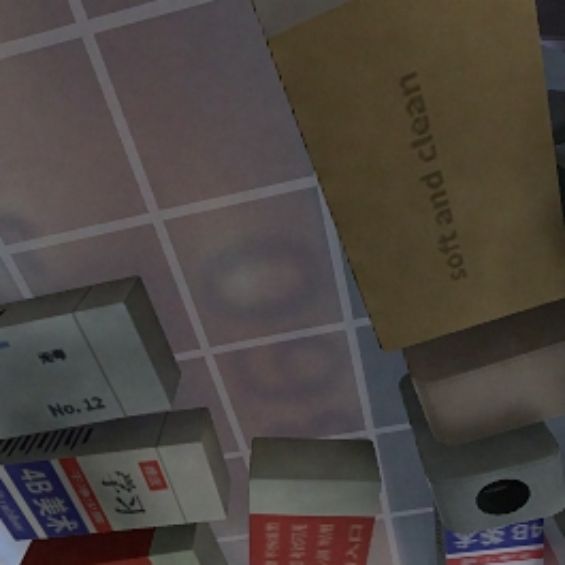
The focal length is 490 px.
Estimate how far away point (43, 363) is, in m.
0.085
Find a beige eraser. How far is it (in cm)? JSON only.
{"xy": [410, 71], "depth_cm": 5.0}
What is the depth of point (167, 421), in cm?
10.1
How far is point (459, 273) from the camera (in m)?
0.062
